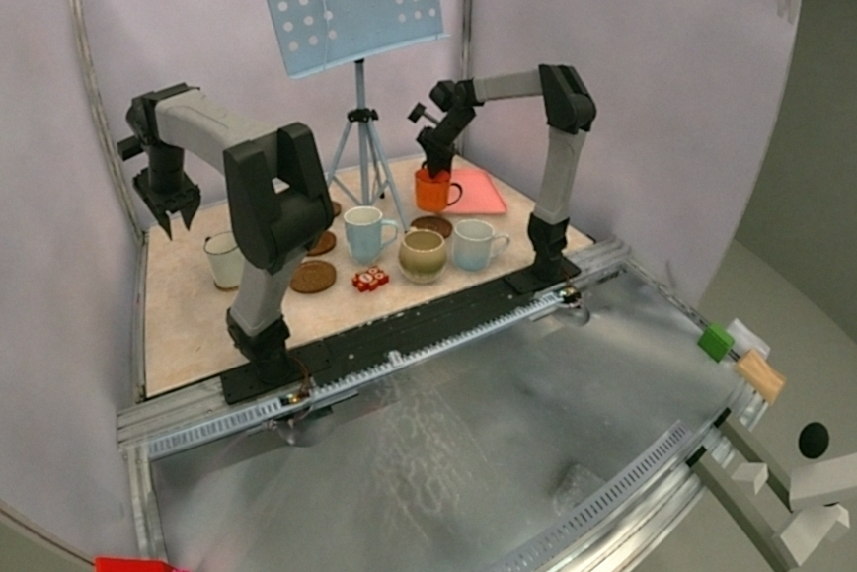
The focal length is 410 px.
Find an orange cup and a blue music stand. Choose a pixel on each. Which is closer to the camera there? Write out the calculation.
Orange cup: pixel (432, 197), depth ≈ 93.4 cm
Blue music stand: pixel (360, 21), depth ≈ 67.3 cm
Compare the depths: 67.3 < 93.4
Answer: blue music stand
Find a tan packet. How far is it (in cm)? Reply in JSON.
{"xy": [758, 376], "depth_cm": 59.5}
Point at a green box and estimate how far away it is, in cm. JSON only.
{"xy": [721, 347], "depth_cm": 64.6}
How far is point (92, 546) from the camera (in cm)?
35.3
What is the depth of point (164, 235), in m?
1.065
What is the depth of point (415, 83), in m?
1.249
